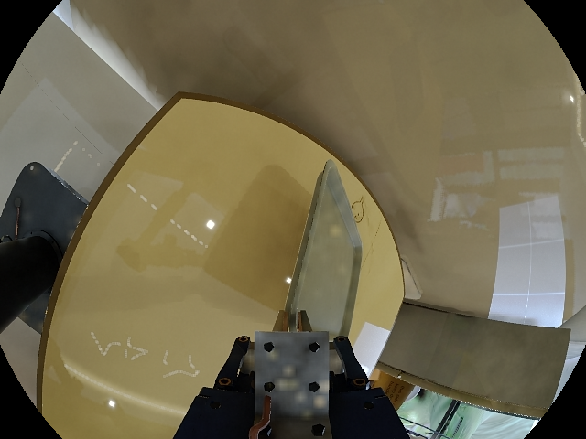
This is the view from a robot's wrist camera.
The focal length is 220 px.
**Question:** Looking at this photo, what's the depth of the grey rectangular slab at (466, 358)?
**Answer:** about 80.8 centimeters

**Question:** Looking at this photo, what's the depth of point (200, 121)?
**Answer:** about 27.5 centimeters

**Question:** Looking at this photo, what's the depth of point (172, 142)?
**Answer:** about 25.4 centimeters

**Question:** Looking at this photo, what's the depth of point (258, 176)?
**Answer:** about 33.6 centimeters

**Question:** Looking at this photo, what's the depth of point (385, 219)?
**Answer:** about 56.6 centimeters

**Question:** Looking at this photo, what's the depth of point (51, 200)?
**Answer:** about 35.4 centimeters

